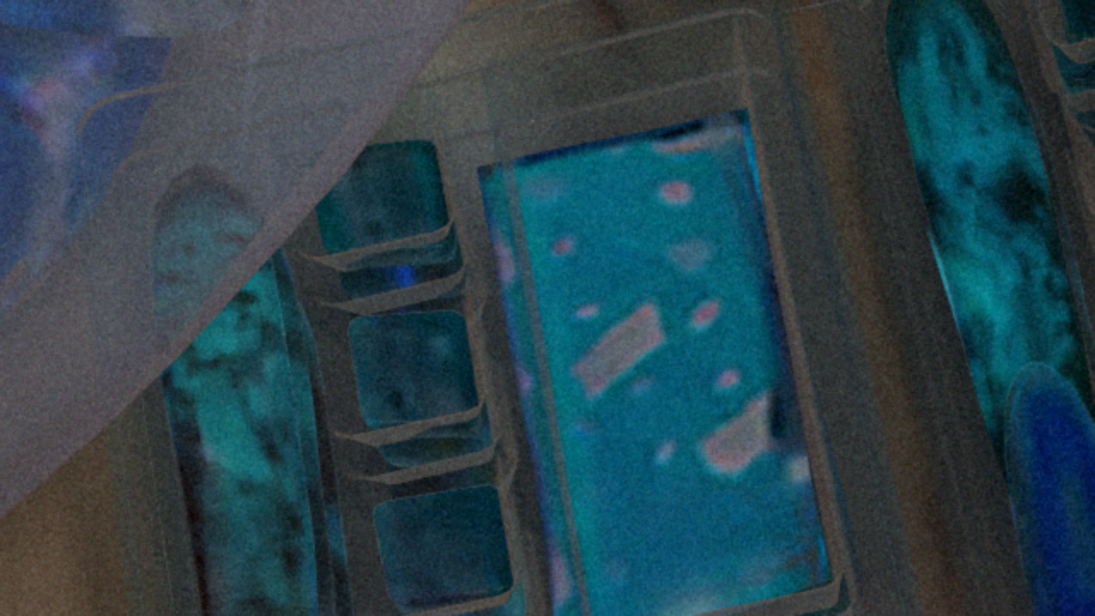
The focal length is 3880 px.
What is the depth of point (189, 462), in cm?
55.1
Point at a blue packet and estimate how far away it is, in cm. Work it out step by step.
Pixel: (635, 339)
Endpoints: (553, 391), (790, 349)
Size in pixels = √((790 − 553)² + (391 − 349)²) = 241 px
Physical size ≈ 3.5 cm
Distance = focal length × physical size ÷ size in pixels = 3880 × 3.5 ÷ 241 = 56.3 cm
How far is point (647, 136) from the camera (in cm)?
56.9
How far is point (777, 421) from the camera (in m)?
0.544
